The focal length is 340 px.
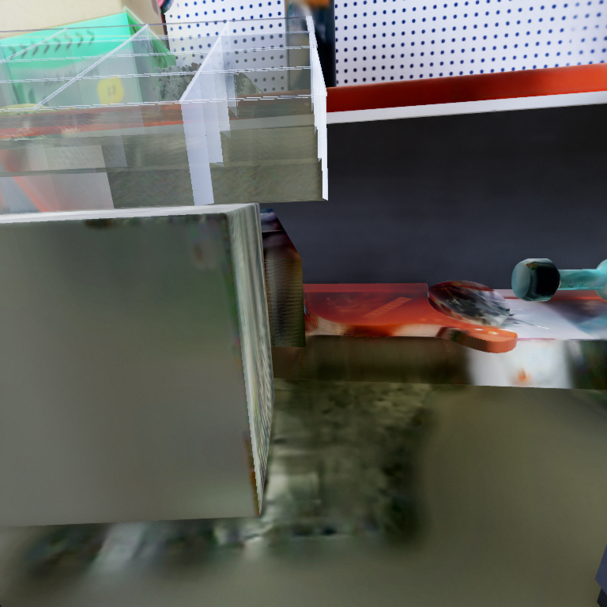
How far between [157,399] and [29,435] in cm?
11.5

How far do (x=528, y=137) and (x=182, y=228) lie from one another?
65.4 centimetres

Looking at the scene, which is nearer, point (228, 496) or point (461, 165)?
point (228, 496)

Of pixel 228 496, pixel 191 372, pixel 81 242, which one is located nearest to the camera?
pixel 81 242

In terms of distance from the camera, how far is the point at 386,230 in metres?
0.690

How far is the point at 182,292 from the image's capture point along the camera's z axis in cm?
24.6

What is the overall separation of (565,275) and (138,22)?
0.791 m

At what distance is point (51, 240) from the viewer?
23.4 centimetres

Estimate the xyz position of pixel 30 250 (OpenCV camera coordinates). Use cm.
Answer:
(-18.8, -3.6, 23.6)

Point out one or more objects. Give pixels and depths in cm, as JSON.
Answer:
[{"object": "clear container", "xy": [137, 108], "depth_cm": 21.3}, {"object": "teal dumbbell", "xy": [544, 280], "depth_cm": 57.3}, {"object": "flat red-orange slab", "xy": [395, 318], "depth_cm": 52.2}]

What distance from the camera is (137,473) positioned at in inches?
11.71

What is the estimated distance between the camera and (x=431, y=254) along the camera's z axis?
2.271 feet

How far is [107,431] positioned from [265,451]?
16.0 centimetres

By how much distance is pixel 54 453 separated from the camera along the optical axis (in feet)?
0.951

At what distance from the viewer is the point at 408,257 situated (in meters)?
0.701

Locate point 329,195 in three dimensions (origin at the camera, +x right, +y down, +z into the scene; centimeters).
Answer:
(5.1, -21.5, 68.4)

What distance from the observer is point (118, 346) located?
0.850 feet

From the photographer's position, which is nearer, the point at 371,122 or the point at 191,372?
the point at 191,372
